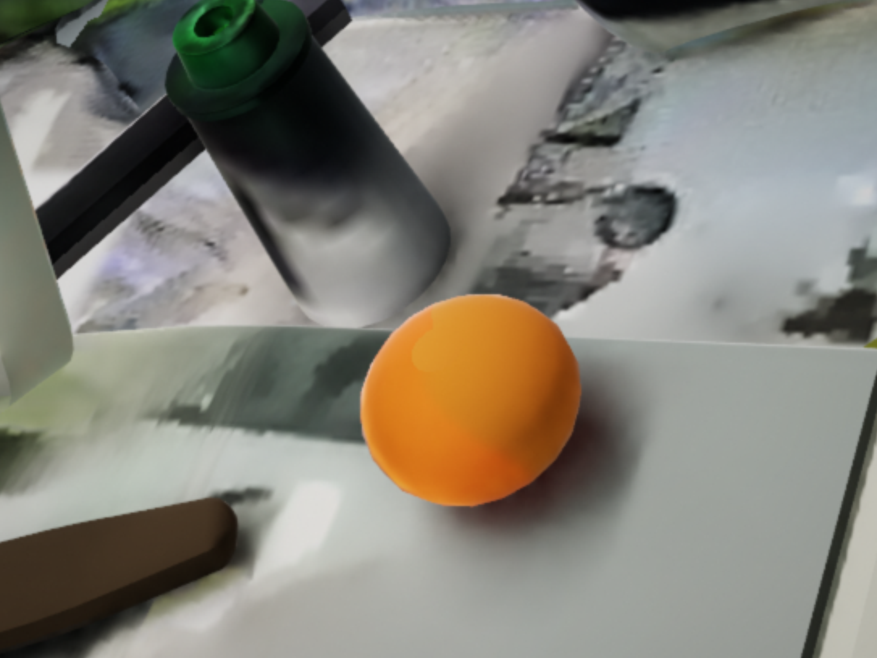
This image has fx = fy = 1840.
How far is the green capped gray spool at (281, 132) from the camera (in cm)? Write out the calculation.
True span: about 13.1 cm
Edges: (193, 6), (405, 307)
Span in the image = sqrt((405 - 193)^2 + (307 - 6)^2) = 368 px
Depth = focal length * true span / span in the image = 1840 * 13.1 / 368 = 65.5 cm
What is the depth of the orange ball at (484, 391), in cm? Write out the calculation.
True span: about 3.3 cm
Edges: (371, 454), (568, 345)
Span in the image = sqrt((568 - 371)^2 + (454 - 345)^2) = 225 px
Depth = focal length * true span / span in the image = 1840 * 3.3 / 225 = 27.0 cm
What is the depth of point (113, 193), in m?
0.61
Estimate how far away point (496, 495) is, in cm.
26.3
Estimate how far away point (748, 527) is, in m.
0.25
